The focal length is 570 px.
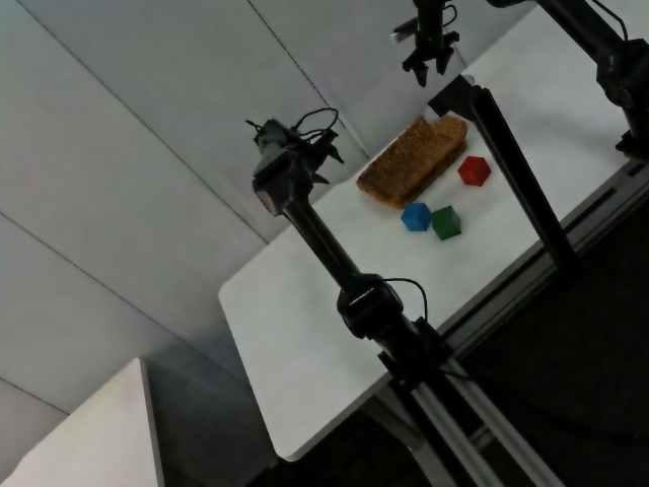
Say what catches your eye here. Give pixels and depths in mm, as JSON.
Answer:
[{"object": "green cube", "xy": [445, 223], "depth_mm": 1257}, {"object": "blue cube", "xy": [416, 222], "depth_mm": 1338}, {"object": "red cube", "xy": [477, 169], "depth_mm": 1313}, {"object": "brown wicker basket", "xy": [404, 184], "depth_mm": 1498}]

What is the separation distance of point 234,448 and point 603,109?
164.1 centimetres

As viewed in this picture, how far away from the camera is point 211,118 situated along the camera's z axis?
150.3 centimetres

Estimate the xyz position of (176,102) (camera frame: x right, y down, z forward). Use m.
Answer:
(-0.378, -0.360, 1.454)

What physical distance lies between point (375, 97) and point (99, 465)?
49.83 inches

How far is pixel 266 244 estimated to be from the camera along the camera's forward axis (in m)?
1.733

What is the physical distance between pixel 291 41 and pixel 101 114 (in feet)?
1.697

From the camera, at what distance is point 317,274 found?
1.495 metres

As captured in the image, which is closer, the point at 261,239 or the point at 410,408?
the point at 261,239

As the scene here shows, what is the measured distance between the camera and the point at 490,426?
2.920 ft

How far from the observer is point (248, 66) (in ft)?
4.863

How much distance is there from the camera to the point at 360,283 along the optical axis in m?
0.959

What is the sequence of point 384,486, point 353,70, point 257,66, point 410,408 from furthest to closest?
point 410,408, point 384,486, point 353,70, point 257,66

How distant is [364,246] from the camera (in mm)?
1454

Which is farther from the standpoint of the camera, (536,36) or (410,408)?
(410,408)

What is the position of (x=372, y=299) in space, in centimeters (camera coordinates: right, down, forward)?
(8.2, 9.5, 96.0)

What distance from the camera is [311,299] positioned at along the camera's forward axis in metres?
1.443

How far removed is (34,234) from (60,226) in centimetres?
6.5
